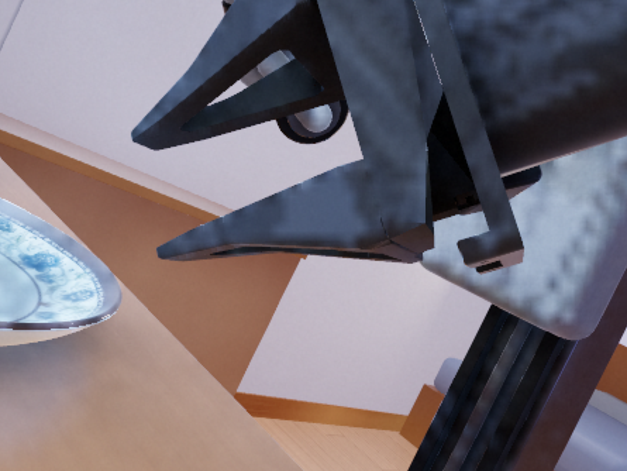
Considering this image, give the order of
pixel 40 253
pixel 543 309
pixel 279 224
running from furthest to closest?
pixel 543 309 → pixel 40 253 → pixel 279 224

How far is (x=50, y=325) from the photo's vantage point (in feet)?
0.571

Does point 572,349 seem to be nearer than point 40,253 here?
No

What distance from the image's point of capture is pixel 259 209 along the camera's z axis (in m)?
0.156

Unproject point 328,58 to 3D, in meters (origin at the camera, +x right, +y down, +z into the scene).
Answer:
(0.005, -0.052, 0.178)

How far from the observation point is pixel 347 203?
139 mm

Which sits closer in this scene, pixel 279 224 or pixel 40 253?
pixel 279 224

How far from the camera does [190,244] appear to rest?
0.174 meters

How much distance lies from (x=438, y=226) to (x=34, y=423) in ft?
1.508

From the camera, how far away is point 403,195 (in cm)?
13.6

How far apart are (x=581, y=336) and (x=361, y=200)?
0.451 meters

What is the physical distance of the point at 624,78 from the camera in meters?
0.134

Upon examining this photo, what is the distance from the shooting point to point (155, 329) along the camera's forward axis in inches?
11.32

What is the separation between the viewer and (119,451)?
6.73 inches

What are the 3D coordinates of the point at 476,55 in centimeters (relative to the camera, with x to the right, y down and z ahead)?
(3.8, -4.1, 13.8)

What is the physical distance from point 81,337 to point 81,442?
0.250 ft

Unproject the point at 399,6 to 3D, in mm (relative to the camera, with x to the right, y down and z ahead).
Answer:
(20, -53, 140)

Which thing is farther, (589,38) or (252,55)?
(252,55)

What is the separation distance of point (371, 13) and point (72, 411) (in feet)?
0.459

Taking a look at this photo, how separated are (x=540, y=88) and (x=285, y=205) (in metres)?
0.066

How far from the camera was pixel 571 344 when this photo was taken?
0.584 meters

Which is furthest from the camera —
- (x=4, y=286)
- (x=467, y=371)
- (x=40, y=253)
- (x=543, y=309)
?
(x=467, y=371)

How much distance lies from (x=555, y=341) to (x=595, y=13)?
50.4 cm
